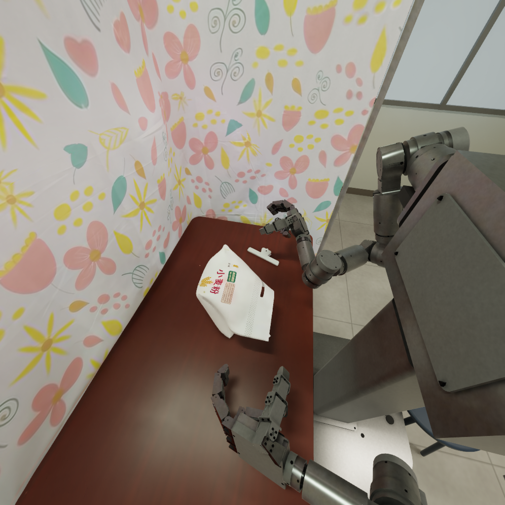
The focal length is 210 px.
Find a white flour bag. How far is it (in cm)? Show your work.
Pixel: (237, 291)
Endpoints: (204, 269), (269, 332)
Size in pixels = √((269 − 204)² + (332 − 269)²) = 91 px
True size ≈ 26.9 cm
Depth = focal length × true size ÷ size in pixels = 210 × 26.9 ÷ 91 = 62.1 cm
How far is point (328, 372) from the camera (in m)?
0.71
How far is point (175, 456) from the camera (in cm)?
48.2
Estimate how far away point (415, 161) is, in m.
0.47
